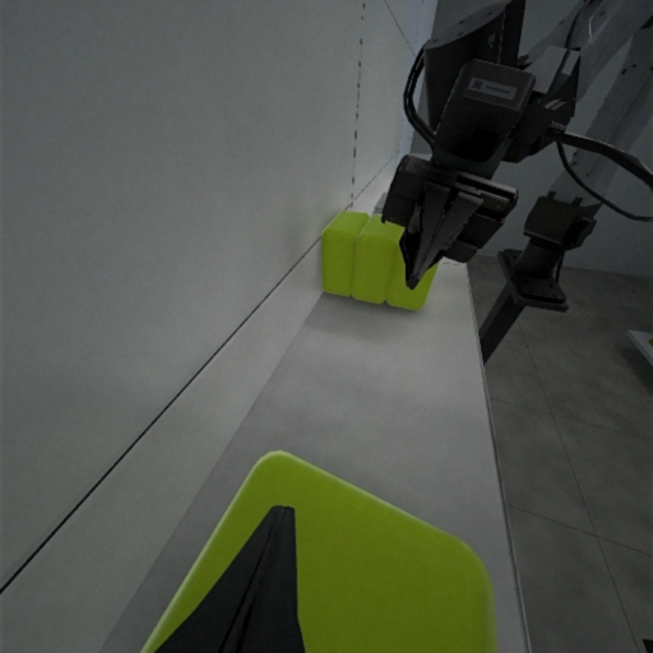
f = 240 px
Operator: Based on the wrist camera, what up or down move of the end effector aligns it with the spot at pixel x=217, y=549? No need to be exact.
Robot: 0.05 m down
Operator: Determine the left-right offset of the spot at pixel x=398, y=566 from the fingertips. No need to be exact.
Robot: 0.04 m to the right
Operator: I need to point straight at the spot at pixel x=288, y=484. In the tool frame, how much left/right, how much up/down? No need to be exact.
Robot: 0.01 m to the left, 0.03 m down
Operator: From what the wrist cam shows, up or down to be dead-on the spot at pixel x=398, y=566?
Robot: down
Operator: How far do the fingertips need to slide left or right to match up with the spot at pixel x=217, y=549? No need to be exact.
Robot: 0.04 m to the left
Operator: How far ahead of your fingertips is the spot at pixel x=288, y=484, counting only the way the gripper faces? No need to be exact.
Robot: 0.05 m
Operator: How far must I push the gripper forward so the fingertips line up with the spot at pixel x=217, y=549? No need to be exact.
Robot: 0.03 m
